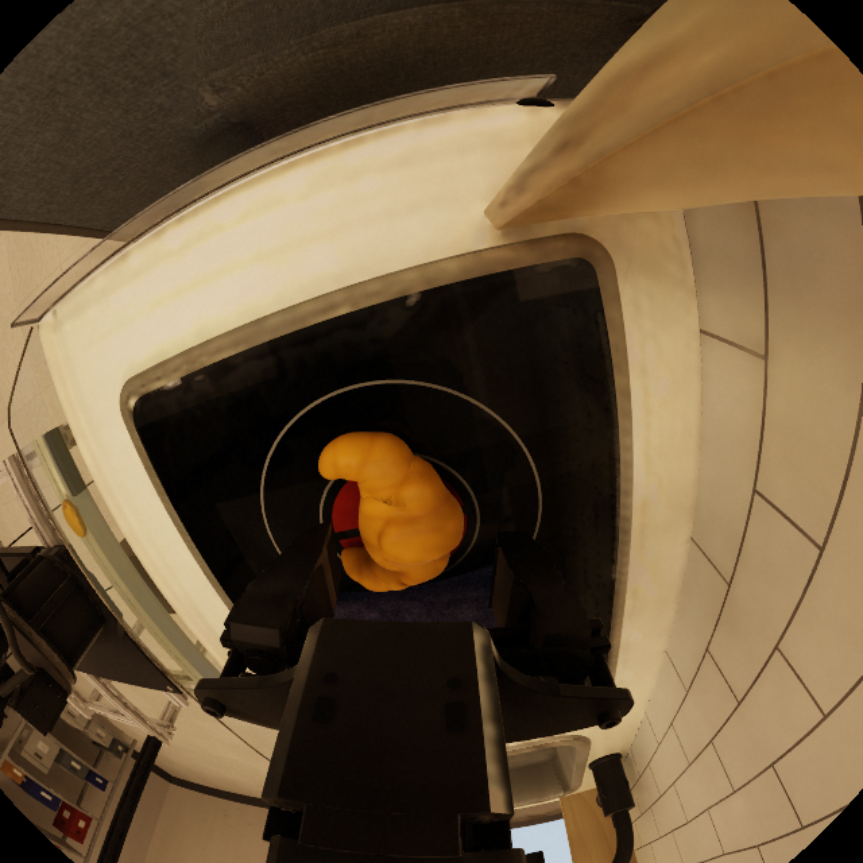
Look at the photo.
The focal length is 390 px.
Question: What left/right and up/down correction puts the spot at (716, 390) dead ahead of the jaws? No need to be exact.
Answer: 11 centimeters to the right, 6 centimeters up.

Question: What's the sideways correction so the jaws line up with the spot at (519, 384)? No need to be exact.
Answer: 3 centimeters to the right.

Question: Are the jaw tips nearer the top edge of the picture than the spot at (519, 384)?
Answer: Nope.

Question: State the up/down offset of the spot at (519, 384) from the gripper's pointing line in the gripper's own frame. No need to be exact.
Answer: 5 centimeters up.

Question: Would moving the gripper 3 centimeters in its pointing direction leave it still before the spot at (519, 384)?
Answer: Nope.

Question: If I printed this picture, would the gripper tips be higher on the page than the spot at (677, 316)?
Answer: Nope.

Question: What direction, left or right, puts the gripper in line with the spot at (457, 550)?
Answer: Right.

